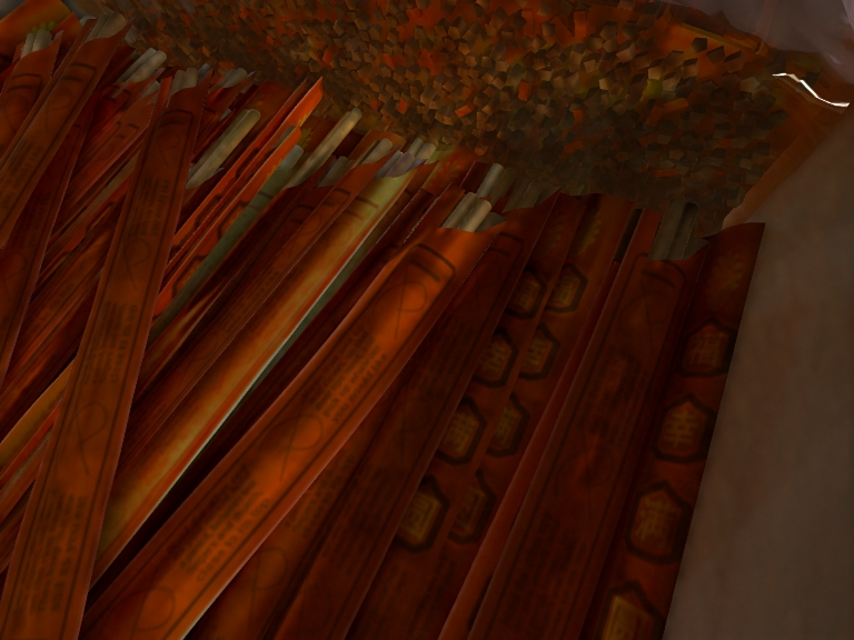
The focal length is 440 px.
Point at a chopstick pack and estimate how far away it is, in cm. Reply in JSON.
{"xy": [669, 258], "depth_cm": 14.6}
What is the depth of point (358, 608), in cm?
11.5
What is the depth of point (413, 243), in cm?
15.5
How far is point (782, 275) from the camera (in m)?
0.115
